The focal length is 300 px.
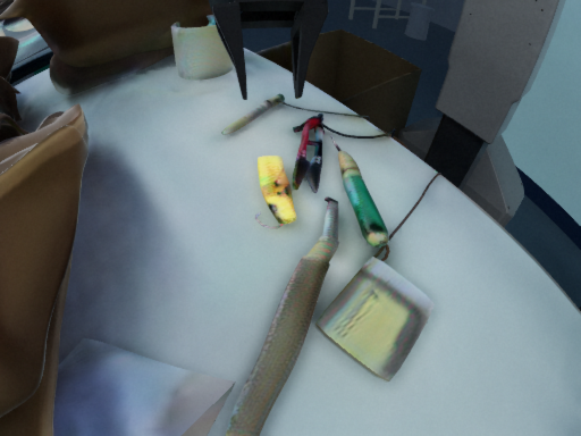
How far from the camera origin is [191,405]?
0.456 feet

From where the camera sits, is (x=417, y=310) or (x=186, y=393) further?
(x=417, y=310)

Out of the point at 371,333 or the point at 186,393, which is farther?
the point at 371,333

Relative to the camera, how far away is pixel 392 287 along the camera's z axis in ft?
0.613

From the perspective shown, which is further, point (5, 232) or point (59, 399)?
point (59, 399)

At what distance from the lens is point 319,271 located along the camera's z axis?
0.193 metres

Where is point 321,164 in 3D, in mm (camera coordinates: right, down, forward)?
(28, -49, 267)

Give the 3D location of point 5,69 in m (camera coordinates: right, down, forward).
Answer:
(-0.392, -0.204, 0.236)

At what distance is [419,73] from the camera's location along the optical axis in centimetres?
83.5

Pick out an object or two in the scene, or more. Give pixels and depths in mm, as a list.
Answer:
- green handled awl (380, 236): 208 mm
- yellow block (268, 168): 252 mm
- small block (387, 327): 168 mm

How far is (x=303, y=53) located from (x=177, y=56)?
256mm

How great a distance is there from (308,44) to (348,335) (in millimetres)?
208

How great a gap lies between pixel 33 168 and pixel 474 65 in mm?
700

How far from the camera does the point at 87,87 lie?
384 millimetres

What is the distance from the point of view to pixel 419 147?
35.53 inches

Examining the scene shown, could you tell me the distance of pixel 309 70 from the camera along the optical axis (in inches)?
41.14

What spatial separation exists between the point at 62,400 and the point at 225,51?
1.412 feet

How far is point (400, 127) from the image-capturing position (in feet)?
3.238
